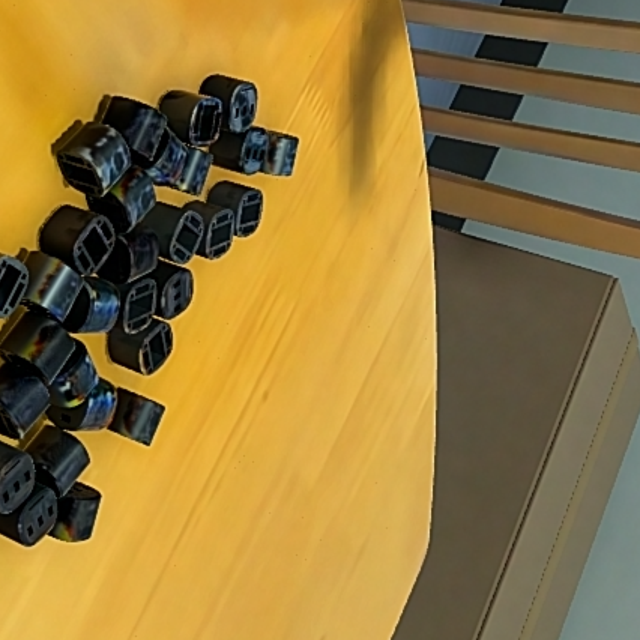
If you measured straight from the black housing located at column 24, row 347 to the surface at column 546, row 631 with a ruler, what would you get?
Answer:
161.7 cm
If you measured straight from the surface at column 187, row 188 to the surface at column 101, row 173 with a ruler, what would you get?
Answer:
4.1 cm
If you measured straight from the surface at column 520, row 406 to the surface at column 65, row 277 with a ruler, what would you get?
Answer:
135.1 cm
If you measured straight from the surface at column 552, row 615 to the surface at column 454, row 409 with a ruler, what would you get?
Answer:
38.0 cm
